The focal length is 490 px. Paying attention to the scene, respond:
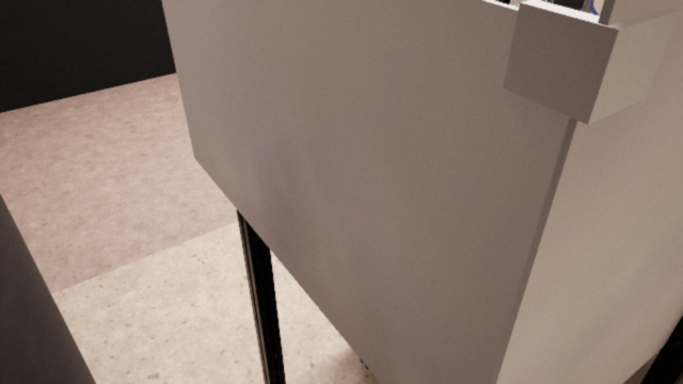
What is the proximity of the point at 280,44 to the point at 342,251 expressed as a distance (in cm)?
23.3

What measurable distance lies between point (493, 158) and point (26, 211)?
2.250m

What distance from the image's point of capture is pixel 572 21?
0.238 meters

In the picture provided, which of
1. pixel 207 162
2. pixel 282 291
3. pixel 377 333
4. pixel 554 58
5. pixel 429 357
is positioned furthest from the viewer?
pixel 282 291

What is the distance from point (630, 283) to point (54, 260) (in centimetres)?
190.3

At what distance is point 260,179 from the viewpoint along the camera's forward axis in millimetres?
703

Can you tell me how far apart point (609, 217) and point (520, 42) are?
16.3 centimetres

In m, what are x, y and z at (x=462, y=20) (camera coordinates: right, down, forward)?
(0.073, -0.104, 0.298)

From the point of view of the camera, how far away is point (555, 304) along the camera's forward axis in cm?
37.9

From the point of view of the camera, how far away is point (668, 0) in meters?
0.247

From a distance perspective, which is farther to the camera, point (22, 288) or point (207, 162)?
point (207, 162)

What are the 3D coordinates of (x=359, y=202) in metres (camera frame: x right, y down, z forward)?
(0.017, 0.010, 0.482)

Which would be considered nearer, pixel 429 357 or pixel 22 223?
pixel 429 357

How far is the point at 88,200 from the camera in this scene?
83.64 inches

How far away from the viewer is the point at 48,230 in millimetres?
1958

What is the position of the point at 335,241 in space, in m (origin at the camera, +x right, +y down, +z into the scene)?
(-0.007, 0.056, 0.560)

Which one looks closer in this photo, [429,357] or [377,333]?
[429,357]

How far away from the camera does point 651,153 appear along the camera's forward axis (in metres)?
0.339

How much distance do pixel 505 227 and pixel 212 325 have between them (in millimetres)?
1410

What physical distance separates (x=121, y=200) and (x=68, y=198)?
0.230 m

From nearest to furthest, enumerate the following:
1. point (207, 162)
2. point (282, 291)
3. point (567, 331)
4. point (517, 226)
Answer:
point (517, 226) < point (567, 331) < point (207, 162) < point (282, 291)

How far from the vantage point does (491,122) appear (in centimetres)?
30.5

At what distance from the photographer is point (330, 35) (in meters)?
0.426
